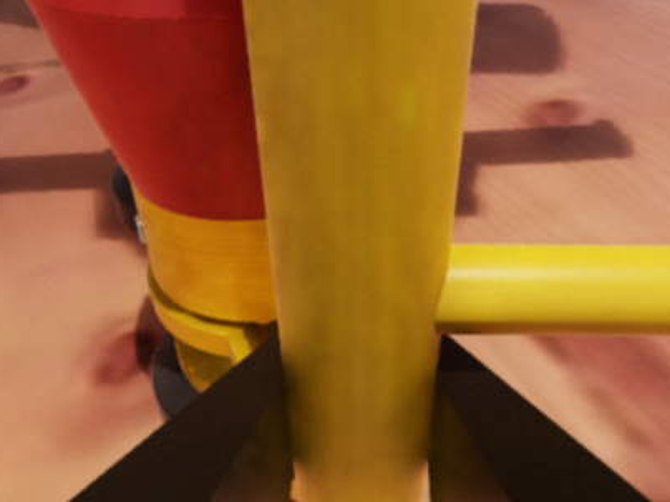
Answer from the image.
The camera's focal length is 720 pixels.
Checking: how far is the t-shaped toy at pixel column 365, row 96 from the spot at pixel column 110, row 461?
roughly 4.0 in
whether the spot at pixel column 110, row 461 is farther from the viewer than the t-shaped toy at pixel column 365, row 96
yes
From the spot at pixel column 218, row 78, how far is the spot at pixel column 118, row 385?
roughly 3.2 in
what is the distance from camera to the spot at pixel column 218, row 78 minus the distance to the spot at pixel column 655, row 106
roughly -6.0 in
